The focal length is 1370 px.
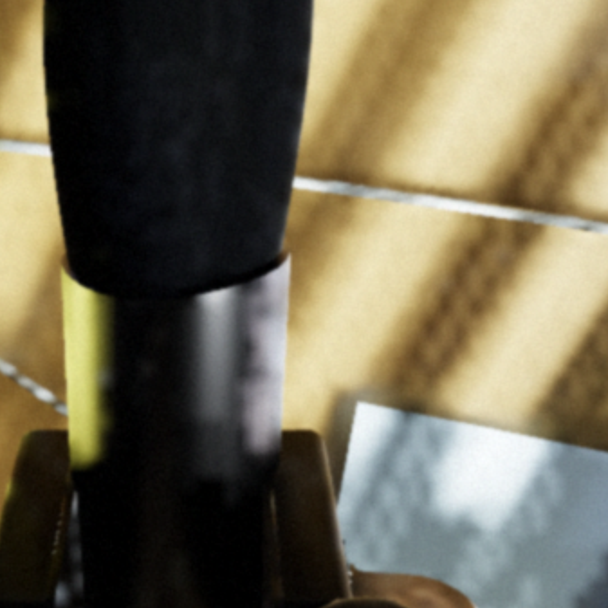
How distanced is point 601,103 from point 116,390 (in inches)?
5.23

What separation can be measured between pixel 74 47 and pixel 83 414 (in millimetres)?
37

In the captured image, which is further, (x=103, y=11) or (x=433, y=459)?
(x=433, y=459)

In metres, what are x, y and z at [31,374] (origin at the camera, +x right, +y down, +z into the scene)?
(-0.050, 0.013, 0.249)

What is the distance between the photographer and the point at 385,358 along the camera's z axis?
0.824ft

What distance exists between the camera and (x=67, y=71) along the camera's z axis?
0.371 feet

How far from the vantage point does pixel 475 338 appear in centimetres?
25.1

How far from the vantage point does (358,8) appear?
0.739ft

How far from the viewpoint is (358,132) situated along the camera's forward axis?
0.767ft

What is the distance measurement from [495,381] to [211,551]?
126 millimetres

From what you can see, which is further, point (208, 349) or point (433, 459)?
point (433, 459)

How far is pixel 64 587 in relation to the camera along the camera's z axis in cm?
12.5

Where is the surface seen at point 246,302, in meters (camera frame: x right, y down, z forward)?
(-0.005, 0.000, 0.126)

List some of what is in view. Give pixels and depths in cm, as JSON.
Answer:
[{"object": "spatula", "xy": [148, 327], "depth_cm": 12.3}]

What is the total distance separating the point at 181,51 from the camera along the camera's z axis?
0.374 ft

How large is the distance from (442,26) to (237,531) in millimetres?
116

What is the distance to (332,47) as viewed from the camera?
0.23 metres
